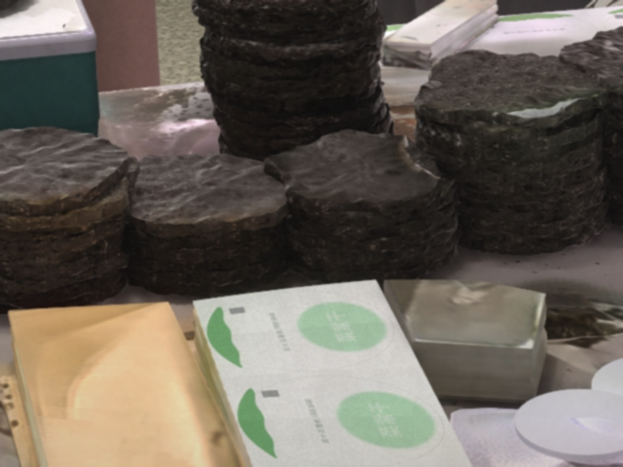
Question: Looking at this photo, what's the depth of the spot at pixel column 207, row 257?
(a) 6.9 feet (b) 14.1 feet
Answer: a

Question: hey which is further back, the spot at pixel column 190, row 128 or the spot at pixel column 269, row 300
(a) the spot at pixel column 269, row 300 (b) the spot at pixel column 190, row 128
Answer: b

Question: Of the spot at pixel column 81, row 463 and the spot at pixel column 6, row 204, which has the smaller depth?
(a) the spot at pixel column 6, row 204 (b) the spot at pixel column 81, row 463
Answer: b

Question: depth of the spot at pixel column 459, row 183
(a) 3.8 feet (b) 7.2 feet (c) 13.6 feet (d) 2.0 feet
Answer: b

